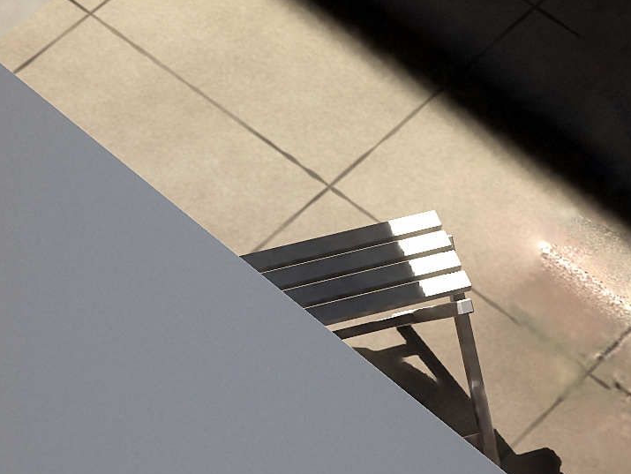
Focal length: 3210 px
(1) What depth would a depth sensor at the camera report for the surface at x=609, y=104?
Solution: 5.00m
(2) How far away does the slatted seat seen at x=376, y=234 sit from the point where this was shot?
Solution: 4.45m
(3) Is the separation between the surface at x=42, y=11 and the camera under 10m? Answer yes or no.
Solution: yes
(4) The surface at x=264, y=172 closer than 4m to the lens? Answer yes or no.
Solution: no
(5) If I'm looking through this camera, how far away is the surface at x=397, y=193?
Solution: 4.88m
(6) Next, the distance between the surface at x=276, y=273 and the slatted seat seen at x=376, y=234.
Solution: 0.16m
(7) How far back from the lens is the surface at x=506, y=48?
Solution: 5.06m
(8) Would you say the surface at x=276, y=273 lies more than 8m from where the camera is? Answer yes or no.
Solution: no
